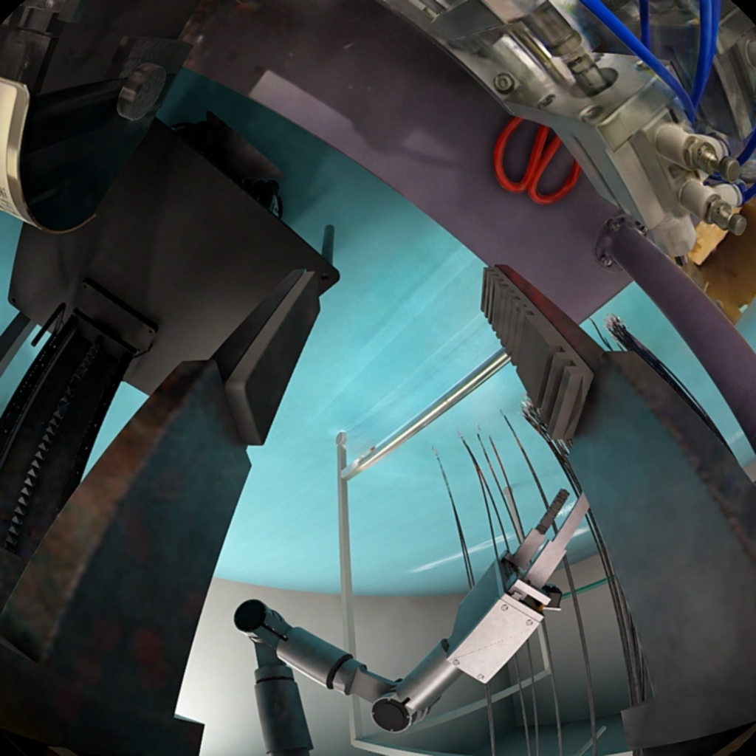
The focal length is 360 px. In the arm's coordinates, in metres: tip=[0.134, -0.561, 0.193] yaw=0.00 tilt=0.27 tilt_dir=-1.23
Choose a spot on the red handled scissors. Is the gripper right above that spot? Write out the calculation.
Red handled scissors: pixel (531, 173)
Going straight down, the gripper lands at: (367, 155)
Error right in the picture ≈ 0.120 m
Error up in the picture ≈ -0.011 m
Picture right, in the arm's axes = (cos(yaw), sin(yaw)) = (cos(0.00), sin(0.00)) = (1.000, 0.000)
Picture up, in the arm's axes = (-sin(yaw), cos(yaw)) = (0.000, 1.000)
Move = error right × picture right + error up × picture up = 0.120 × (1.000, 0.000) + (-0.011) × (0.000, 1.000) = (0.120, -0.011) m
Target = tip + move = (0.134, -0.561) + (0.120, -0.011) = (0.254, -0.572) m
Length of the move = √(0.120² + (-0.011)²) = 0.121 m
Lined up (within 0.02 m)? 0.121 ≥ 0.02, so no
